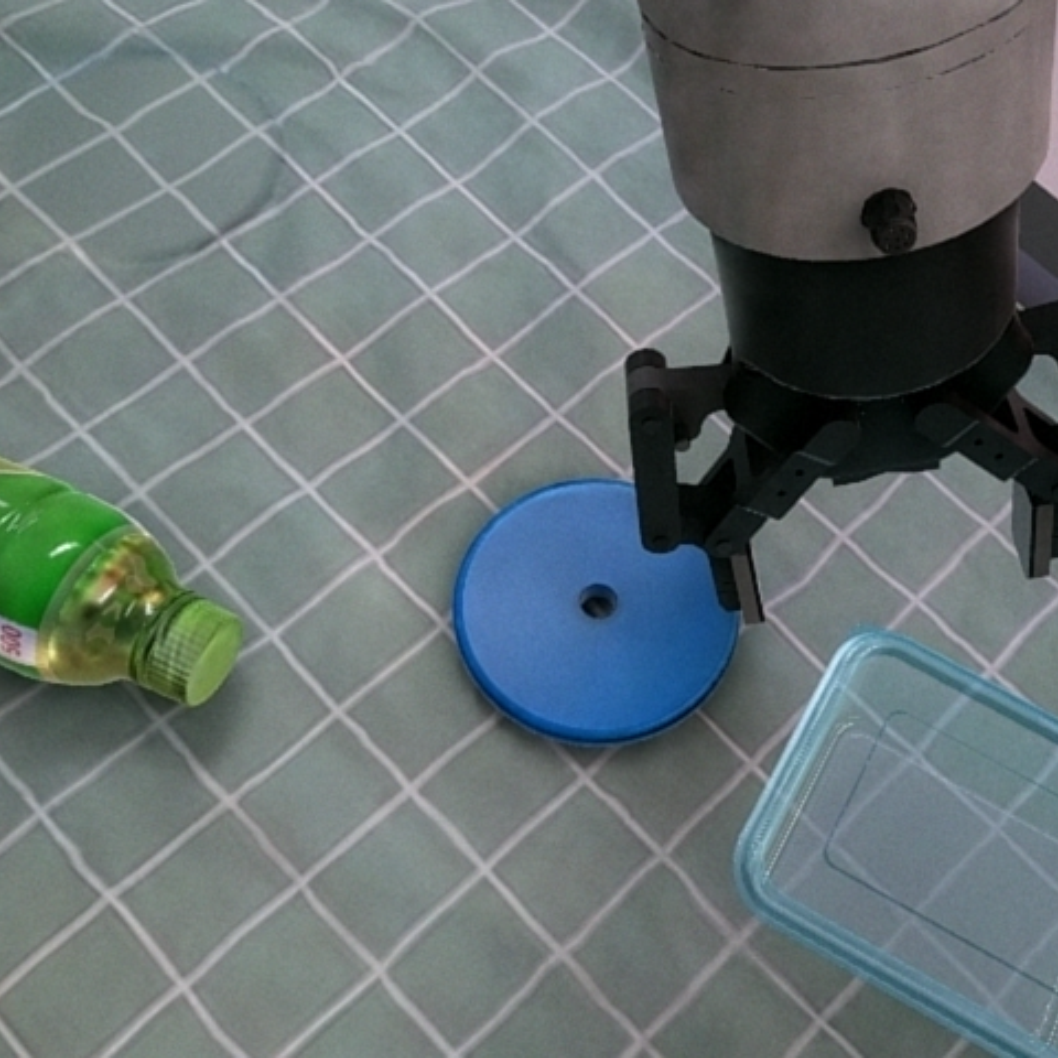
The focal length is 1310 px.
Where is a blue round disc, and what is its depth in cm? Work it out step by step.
Position in the image: (499, 624)
Endpoints: (490, 520), (687, 717)
Apparent span = √((687 − 490)² + (717 − 520)²) = 279 px
Actual span ≈ 10.7 cm
Depth = focal length × actual span / apparent span = 1310 × 10.7 / 279 = 50.2 cm
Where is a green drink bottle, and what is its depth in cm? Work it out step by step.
Position in the image: (58, 565)
Endpoints: (17, 672), (94, 498)
Apparent span = √((94 − 17)² + (672 − 498)²) = 190 px
Actual span ≈ 6.3 cm
Depth = focal length × actual span / apparent span = 1310 × 6.3 / 190 = 43.4 cm
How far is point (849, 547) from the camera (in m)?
0.531
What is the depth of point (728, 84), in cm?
25.9
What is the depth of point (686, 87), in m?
0.269
